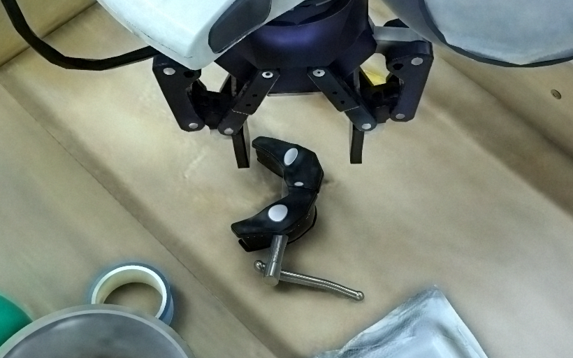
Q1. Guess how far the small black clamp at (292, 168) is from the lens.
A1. Around 62.5 centimeters

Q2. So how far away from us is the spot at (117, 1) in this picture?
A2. Around 39.6 centimeters

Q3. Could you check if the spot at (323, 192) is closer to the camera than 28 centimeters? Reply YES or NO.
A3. NO

